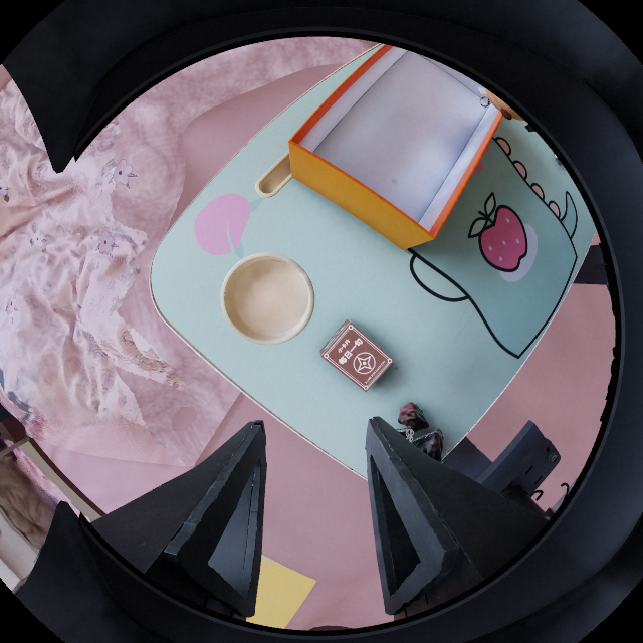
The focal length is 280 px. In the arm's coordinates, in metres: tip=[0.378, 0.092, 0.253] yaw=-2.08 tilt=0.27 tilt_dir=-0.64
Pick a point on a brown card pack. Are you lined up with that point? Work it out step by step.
Brown card pack: pixel (349, 355)
Spot straight below the gripper: (309, 342)
Gap right in the picture ≈ 0.034 m
Gap up in the picture ≈ -0.008 m
Picture right, in the arm's axes = (cos(yaw), sin(yaw)) = (cos(-2.08), sin(-2.08)) = (-0.487, -0.873)
Picture up, in the arm's axes = (-sin(yaw), cos(yaw)) = (0.873, -0.487)
Move = gap right · picture right + gap up · picture up = 0.034 · (-0.487, -0.873) + (-0.008) · (0.873, -0.487) = (-0.024, -0.026) m
New position = tip + move = (0.378, 0.092) + (-0.024, -0.026) = (0.354, 0.066) m
Length of the move = √((-0.024)² + (-0.026)²) = 0.035 m
Lined up (within 0.02 m)? 0.035 ≥ 0.02, so no
